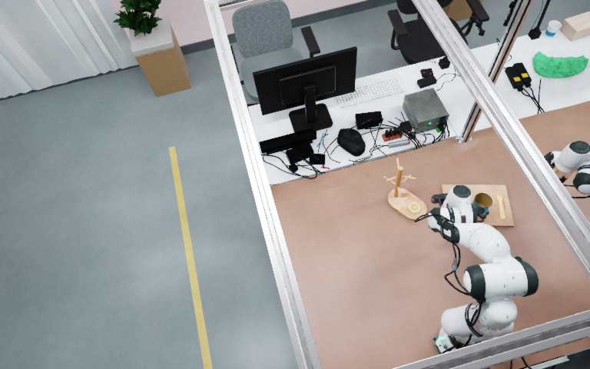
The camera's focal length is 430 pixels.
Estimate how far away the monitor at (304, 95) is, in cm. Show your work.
Real size ≈ 55.7 cm
Opposite edges: (260, 107), (354, 83)
Apparent size = √((354 − 260)² + (107 − 83)²) = 97 px
Distance from the camera = focal length × real size / apparent size = 430 × 55.7 / 97 = 246.9 cm
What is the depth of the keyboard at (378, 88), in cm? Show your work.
Real size ≈ 41.7 cm
Opposite edges: (337, 100), (401, 83)
Apparent size = √((401 − 337)² + (100 − 83)²) = 66 px
Distance from the camera = focal length × real size / apparent size = 430 × 41.7 / 66 = 271.7 cm
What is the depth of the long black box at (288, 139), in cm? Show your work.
Real size ≈ 32.9 cm
Opposite edges: (260, 147), (316, 133)
Apparent size = √((316 − 260)² + (147 − 133)²) = 58 px
Distance from the camera = focal length × real size / apparent size = 430 × 32.9 / 58 = 243.9 cm
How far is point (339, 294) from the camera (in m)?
2.044
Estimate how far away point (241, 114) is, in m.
1.059
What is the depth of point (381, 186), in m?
2.316
